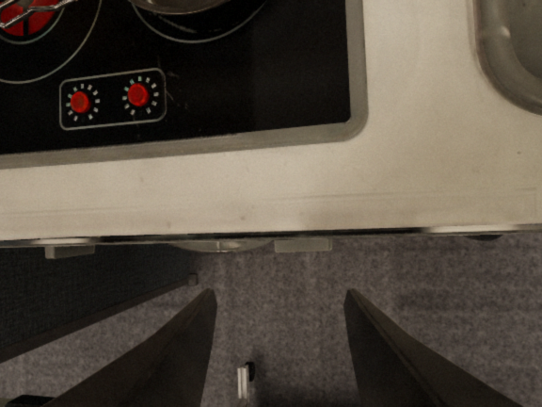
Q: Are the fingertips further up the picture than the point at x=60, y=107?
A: No
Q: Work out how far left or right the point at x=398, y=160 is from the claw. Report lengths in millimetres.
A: Right 57 millimetres
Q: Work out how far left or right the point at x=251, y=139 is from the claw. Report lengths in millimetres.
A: Left 14 millimetres
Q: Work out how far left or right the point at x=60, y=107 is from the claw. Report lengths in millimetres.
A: Left 128 millimetres
